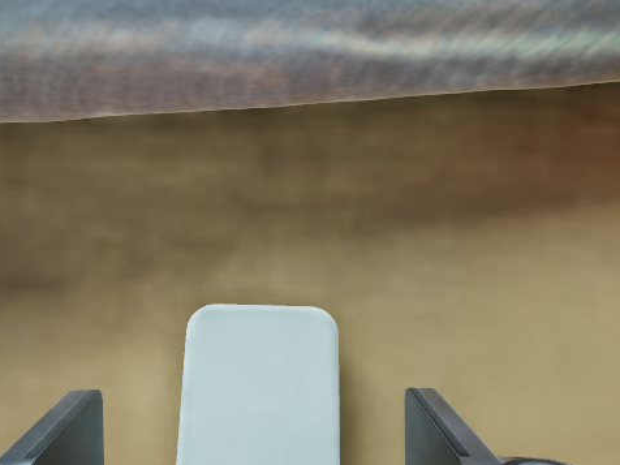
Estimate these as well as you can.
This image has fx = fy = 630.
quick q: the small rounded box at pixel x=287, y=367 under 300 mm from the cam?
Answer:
Yes
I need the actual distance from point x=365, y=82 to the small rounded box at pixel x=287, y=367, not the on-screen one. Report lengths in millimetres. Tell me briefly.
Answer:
Roughly 90 mm.
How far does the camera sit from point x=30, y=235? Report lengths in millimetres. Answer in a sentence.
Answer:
Its depth is about 202 mm.
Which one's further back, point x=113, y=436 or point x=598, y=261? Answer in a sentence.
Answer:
My answer is point x=598, y=261.
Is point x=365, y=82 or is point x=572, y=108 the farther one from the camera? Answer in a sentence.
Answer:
Point x=572, y=108 is the more distant one.
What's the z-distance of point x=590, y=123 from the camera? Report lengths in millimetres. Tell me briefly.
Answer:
229 mm or so.
